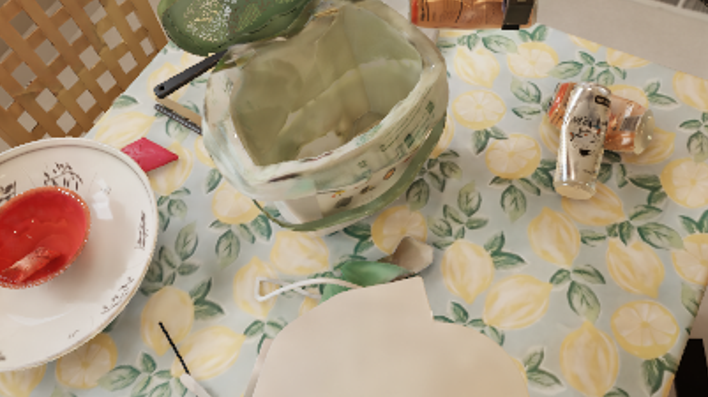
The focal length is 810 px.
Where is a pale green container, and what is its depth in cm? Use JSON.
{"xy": [355, 53], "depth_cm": 109.7}
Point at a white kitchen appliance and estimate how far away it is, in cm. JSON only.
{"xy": [401, 373], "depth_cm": 67.0}
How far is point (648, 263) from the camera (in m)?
1.042
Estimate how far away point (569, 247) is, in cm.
106.3
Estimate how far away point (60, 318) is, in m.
1.053
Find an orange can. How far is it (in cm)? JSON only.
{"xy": [461, 14], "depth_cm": 95.6}
